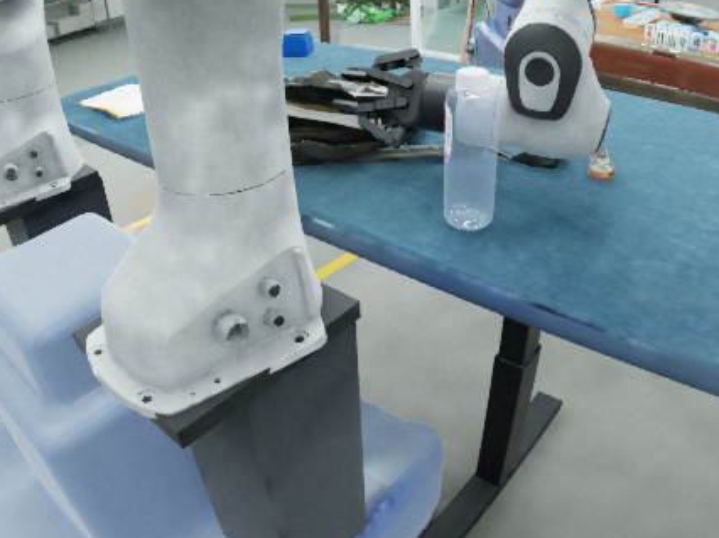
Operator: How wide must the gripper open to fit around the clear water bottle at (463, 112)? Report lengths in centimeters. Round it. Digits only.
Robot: 6
